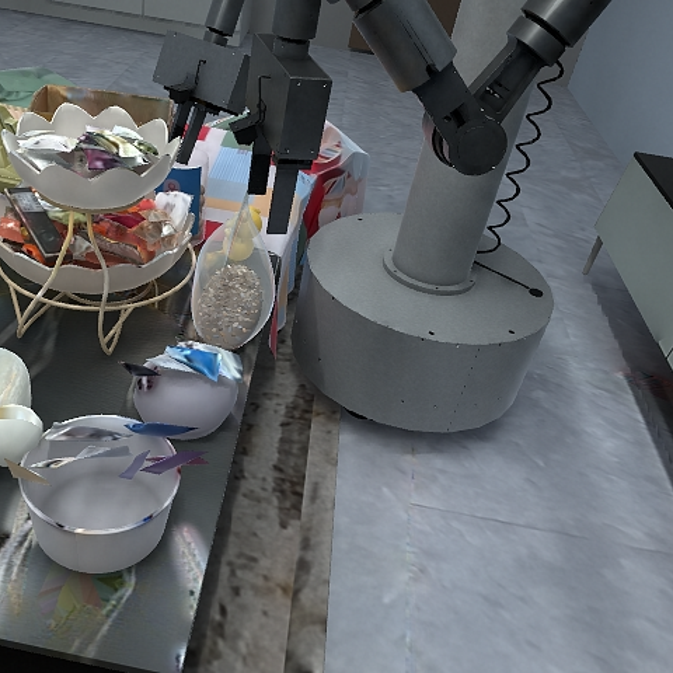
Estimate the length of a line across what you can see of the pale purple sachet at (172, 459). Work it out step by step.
Actual size ≈ 7.0 cm
Opposite edges: (129, 466), (203, 455)
Size in the image = √((203 - 129)² + (466 - 455)²) = 75 px
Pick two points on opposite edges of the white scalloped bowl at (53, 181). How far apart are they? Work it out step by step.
Actual size ≈ 18.8 cm
Opposite edges: (5, 150), (173, 163)
Size in the image = √((173 - 5)² + (163 - 150)²) = 169 px
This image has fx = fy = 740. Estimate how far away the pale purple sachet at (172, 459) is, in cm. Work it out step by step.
Distance = focal length × actual size / size in the image = 740 × 7.0 / 75 = 69.1 cm
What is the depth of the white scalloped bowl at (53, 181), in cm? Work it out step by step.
Distance = focal length × actual size / size in the image = 740 × 18.8 / 169 = 82.3 cm
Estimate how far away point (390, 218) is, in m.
1.699
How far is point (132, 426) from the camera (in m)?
0.738
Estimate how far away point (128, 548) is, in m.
0.689
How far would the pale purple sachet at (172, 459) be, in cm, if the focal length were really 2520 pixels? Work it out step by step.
Distance = focal length × actual size / size in the image = 2520 × 7.0 / 75 = 235.2 cm
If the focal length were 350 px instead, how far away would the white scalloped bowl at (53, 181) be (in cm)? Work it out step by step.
Distance = focal length × actual size / size in the image = 350 × 18.8 / 169 = 38.9 cm
